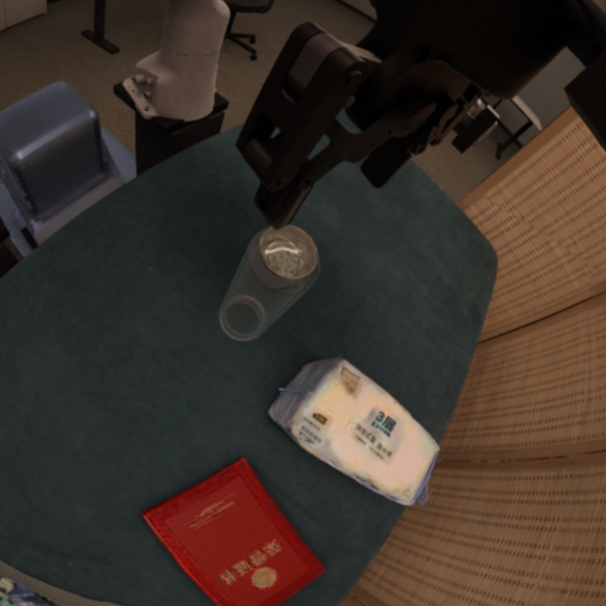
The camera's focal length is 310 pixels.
- Report the point-to-point distance between the spot at pixel 445,320 and the white tissue pack @ 377,433.
A) 34.2cm
B) 124.0cm
C) 80.7cm
D) 52.5cm
- A
- From this vantage point, how far off is the white tissue pack @ 377,433?
A) 34.7cm
B) 18.9cm
- A
- need distance the red certificate booklet @ 272,563 to the spot at pixel 102,443
A) 26.7cm
B) 57.1cm
- A
